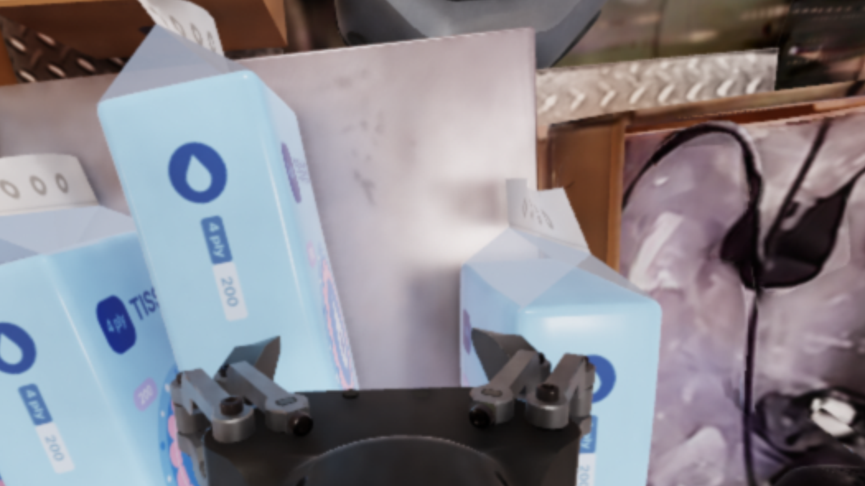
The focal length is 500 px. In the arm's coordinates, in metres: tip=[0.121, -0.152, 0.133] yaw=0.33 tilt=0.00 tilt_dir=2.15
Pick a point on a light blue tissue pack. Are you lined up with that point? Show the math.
Light blue tissue pack: pixel (262, 264)
Going straight down, the gripper lands at: (367, 264)
Gap right in the picture ≈ -0.058 m
Gap up in the picture ≈ 0.029 m
Picture right, in the arm's axes = (cos(yaw), sin(yaw)) = (cos(0.33), sin(0.33)) = (0.946, 0.324)
Picture up, in the arm's axes = (-sin(yaw), cos(yaw)) = (-0.324, 0.946)
Move = gap right × picture right + gap up × picture up = -0.058 × (0.946, 0.324) + 0.029 × (-0.324, 0.946) = (-0.064, 0.009) m
New position = tip + move = (0.121, -0.152) + (-0.064, 0.009) = (0.057, -0.143) m
Length of the move = √((-0.064)² + 0.009²) = 0.065 m
Lined up (within 0.02 m)? 0.065 ≥ 0.02, so no
